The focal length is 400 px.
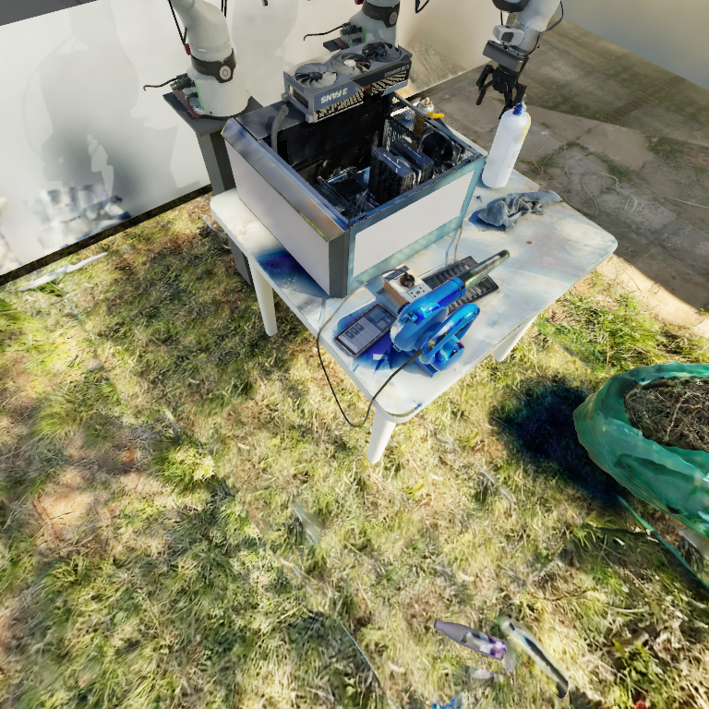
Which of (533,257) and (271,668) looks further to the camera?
(271,668)

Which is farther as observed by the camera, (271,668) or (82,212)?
(82,212)

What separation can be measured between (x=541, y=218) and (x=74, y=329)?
6.358 ft

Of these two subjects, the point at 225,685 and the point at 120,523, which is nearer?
the point at 225,685

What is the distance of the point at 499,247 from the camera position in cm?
114.6

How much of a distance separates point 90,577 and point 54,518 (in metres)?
0.284

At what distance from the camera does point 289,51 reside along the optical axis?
1.620m

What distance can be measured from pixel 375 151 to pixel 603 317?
56.58 inches

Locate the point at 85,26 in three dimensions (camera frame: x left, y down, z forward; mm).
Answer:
(817, -996, 1215)

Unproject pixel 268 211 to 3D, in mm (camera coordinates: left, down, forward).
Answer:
(227, -375, 1054)

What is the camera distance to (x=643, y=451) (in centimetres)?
127.2

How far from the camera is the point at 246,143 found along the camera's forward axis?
97.5 centimetres

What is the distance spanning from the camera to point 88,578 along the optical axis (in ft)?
4.353

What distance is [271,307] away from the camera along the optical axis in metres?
1.631

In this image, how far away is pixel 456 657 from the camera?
1.244 meters

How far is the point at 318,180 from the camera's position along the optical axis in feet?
3.933

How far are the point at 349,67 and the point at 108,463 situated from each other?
158.3 cm
